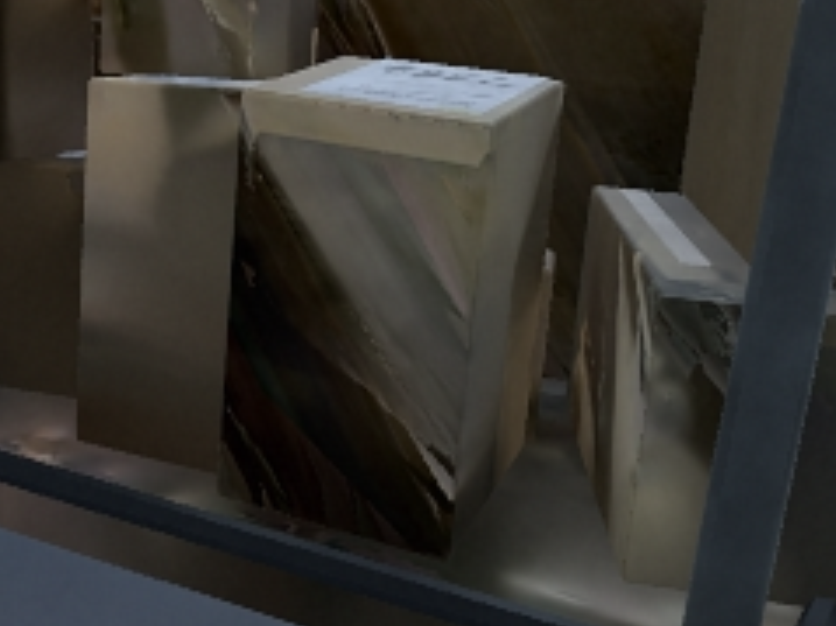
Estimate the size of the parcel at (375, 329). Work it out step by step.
Physical size ≈ 20.8 cm
Edge pixels: (352, 534), (407, 60)
Size in the image = sqrt((407 - 352)^2 + (534 - 60)^2) = 477 px
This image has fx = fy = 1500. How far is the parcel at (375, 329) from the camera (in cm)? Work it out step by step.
Depth = focal length * physical size / size in the image = 1500 * 20.8 / 477 = 65.4 cm
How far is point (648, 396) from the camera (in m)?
0.576
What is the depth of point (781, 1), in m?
0.599
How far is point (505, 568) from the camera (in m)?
0.602
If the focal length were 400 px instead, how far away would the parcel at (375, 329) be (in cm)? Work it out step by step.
Depth = focal length * physical size / size in the image = 400 * 20.8 / 477 = 17.4 cm
